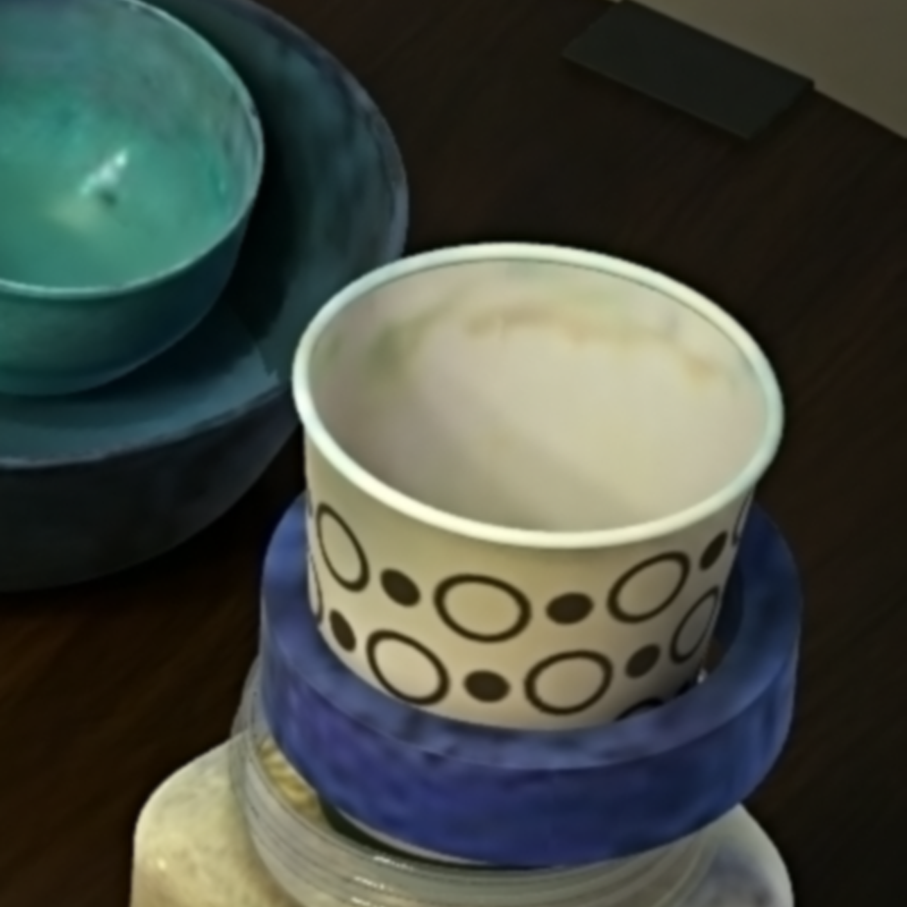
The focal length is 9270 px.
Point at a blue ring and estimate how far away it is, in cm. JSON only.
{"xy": [545, 817], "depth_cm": 165.6}
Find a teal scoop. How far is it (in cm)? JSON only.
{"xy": [19, 166], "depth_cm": 201.8}
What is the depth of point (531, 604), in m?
1.634
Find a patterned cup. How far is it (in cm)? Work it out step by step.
Position in the image: (468, 402)
Edges: (306, 486), (755, 486)
Size in the image = 755 - 306 = 449 px
Physical size ≈ 8.0 cm
Depth = focal length · physical size / size in the image = 9270 · 8.0 / 449 = 165.2 cm
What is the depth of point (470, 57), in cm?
208.1
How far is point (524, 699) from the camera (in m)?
1.651
